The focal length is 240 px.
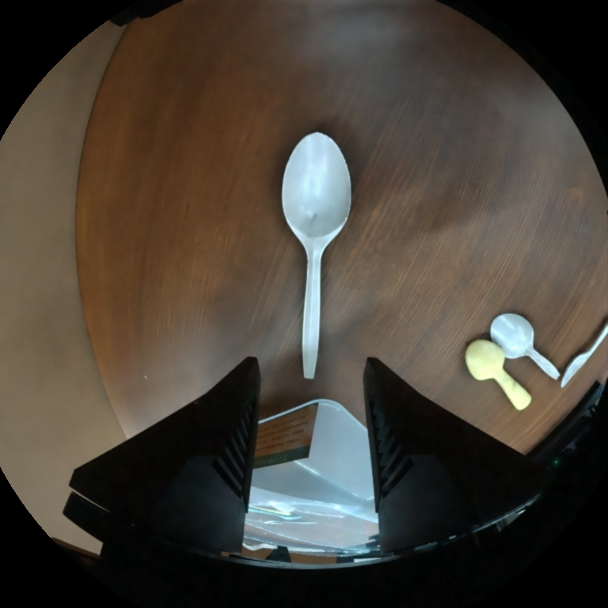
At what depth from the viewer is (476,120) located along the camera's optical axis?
0.089 metres

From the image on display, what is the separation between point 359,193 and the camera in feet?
0.406

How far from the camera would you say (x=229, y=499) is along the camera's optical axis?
0.170 feet

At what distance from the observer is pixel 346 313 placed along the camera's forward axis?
15.8 cm

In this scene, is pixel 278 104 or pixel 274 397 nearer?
pixel 278 104

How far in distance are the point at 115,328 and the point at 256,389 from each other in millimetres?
215

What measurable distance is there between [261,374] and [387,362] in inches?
4.04

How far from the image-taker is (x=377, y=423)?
76 millimetres

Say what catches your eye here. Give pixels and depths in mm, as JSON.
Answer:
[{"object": "yellow spoon", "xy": [480, 354], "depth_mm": 147}, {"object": "white spoon", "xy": [320, 166], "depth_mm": 112}]

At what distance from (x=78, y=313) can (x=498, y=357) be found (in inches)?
16.85

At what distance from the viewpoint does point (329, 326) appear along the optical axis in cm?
16.4

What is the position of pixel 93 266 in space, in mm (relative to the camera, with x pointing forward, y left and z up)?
(169, 210, 37)

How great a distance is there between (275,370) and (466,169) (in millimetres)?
202

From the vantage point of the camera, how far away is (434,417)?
0.047 metres

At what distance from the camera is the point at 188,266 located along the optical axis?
0.157 metres

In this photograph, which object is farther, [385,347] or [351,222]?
[385,347]

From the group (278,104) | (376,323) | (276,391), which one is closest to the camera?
(278,104)

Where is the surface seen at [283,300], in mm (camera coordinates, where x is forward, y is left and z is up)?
(159, 14, 2)
